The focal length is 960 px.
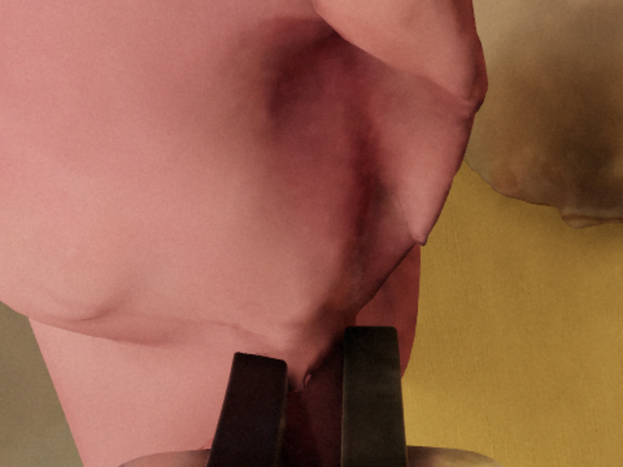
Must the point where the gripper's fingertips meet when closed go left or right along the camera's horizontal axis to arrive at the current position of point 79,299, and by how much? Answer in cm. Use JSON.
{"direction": "left", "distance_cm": 2.9}

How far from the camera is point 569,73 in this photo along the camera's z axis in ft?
1.023

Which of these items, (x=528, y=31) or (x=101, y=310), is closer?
(x=101, y=310)

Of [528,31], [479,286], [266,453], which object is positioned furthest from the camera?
[479,286]

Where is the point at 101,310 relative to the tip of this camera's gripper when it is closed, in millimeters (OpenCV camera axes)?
(-26, -13, -17)

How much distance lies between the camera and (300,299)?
11.9cm

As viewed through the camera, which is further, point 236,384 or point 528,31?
point 528,31

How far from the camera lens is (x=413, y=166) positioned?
12.4 centimetres

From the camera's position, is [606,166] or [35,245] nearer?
[35,245]

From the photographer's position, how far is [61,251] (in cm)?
11.6

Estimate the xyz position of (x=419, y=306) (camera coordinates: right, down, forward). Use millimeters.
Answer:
(48, 32, 424)

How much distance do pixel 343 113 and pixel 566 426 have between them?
28.7 cm

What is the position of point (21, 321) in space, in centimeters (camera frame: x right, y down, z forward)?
(-9.6, 2.9, 32.2)

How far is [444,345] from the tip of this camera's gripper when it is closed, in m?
0.288

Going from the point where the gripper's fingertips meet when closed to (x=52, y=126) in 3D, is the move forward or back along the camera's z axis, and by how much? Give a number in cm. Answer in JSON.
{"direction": "back", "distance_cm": 2.8}

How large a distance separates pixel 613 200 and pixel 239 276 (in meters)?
0.216

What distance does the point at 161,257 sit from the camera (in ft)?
0.376

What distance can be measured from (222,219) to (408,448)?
33mm

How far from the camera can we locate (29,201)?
0.380ft

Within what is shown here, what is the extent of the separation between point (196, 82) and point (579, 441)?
307 mm

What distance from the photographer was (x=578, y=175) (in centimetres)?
31.0

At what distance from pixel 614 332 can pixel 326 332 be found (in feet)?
0.808

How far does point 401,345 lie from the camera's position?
25.7 cm

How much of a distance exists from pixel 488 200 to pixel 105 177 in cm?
28.5

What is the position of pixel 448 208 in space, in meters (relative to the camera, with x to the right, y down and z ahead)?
(0.057, -0.010, 0.398)

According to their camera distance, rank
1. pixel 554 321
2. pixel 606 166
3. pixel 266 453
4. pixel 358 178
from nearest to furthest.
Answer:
1. pixel 266 453
2. pixel 358 178
3. pixel 606 166
4. pixel 554 321

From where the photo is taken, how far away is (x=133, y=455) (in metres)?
0.152
